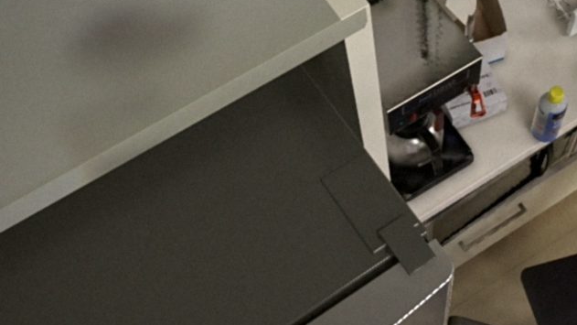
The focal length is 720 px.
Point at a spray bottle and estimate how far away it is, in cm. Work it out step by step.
Pixel: (547, 131)
Endpoints: (535, 112), (562, 121)
Size in the image = sqrt((562 - 535)^2 + (121 - 112)^2) = 28 px
Physical size ≈ 6.6 cm
Distance from the camera = focal length * physical size / size in the image = 720 * 6.6 / 28 = 169.7 cm
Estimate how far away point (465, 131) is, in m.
1.81
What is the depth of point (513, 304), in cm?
244.7
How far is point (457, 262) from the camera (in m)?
2.38
